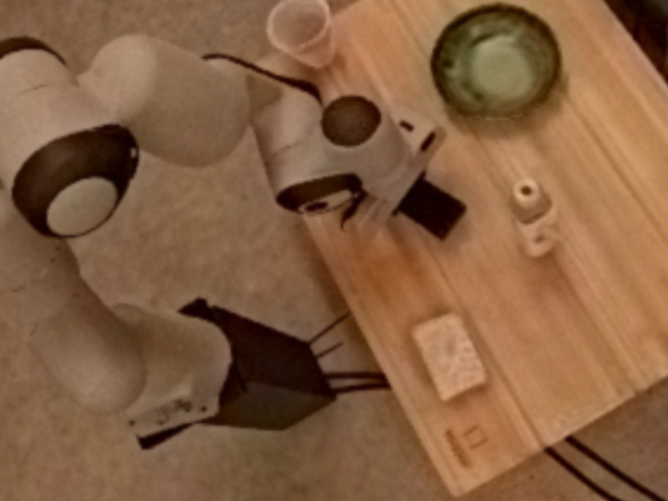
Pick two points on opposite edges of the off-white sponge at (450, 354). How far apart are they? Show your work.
True size ≈ 11.6 cm
Edge pixels: (434, 319), (467, 392)
Size in the image = √((467 - 434)² + (392 - 319)²) = 80 px
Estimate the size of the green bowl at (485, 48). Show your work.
True size ≈ 20.6 cm
Edge pixels: (430, 62), (561, 62)
Size in the image = 561 - 430 = 131 px
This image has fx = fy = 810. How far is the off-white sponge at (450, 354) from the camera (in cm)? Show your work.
Distance = focal length × true size / size in the image = 810 × 11.6 / 80 = 117.5 cm
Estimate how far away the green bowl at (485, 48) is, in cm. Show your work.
Distance = focal length × true size / size in the image = 810 × 20.6 / 131 = 127.4 cm
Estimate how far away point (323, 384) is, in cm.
158.7
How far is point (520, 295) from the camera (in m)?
1.172
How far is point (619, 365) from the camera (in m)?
1.112
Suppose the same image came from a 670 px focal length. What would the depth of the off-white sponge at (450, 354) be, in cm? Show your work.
Distance = focal length × true size / size in the image = 670 × 11.6 / 80 = 97.2 cm
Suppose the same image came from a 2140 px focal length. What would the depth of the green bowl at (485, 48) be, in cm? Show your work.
Distance = focal length × true size / size in the image = 2140 × 20.6 / 131 = 336.5 cm
